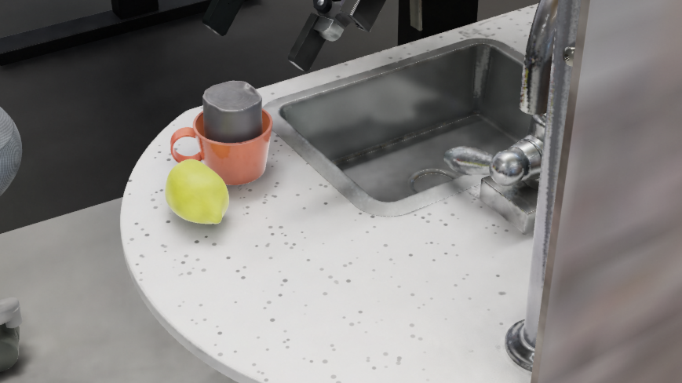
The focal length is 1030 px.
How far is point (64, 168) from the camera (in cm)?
175.4
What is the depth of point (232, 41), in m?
2.15
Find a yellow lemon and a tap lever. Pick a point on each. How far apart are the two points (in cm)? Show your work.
Yellow lemon: at (198, 193), depth ≈ 69.5 cm
Tap lever: at (519, 158), depth ≈ 70.0 cm
Gap across the image ≈ 21.8 cm
Depth gap = 70.0 − 69.5 = 0.5 cm
Straight-line distance = √(gap across the image² + depth gap²) = √(21.8² + 0.5²) = 21.8 cm
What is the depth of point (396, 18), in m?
2.25
